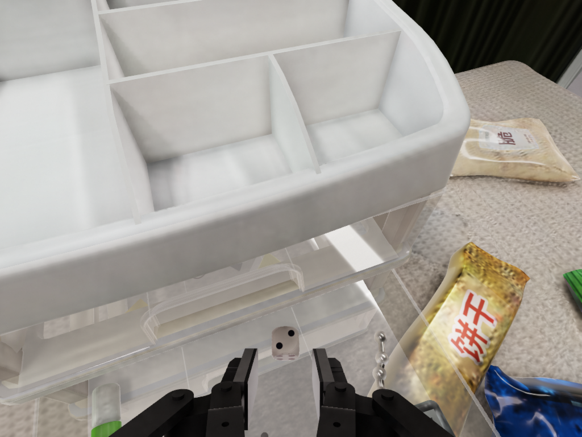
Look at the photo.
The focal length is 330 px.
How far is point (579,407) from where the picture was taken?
About 8.6in
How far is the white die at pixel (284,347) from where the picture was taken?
About 7.7in
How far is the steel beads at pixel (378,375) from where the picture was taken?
About 7.7in
